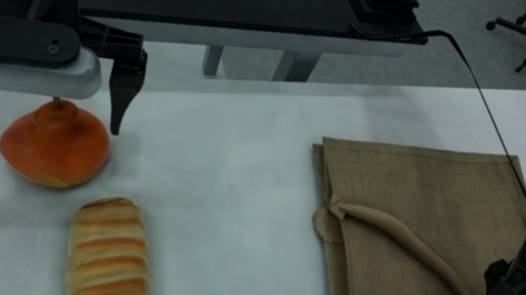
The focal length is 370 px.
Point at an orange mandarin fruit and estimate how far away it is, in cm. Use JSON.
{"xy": [57, 131], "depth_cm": 32.5}
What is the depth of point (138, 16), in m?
0.416
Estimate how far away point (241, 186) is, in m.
0.421
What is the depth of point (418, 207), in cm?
43.6
